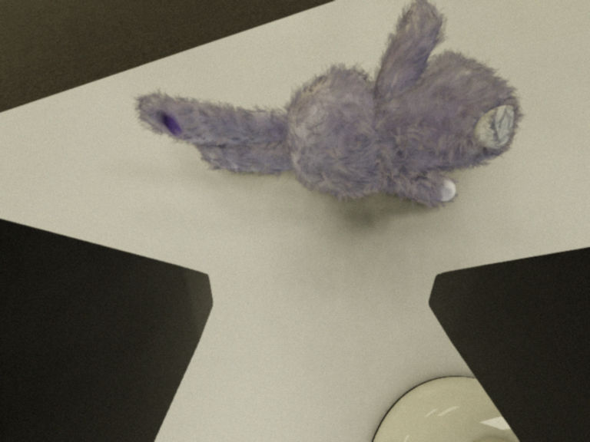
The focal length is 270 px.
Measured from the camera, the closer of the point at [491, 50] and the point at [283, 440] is the point at [283, 440].
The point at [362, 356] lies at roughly 24.1 cm from the camera.
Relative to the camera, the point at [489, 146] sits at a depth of 21.6 cm.
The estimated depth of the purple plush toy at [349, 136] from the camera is 23.7 cm.
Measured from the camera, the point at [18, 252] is 2.7 cm away.
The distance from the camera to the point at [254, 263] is 27.8 cm.
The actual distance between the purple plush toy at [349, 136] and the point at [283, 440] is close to 25.3 cm.
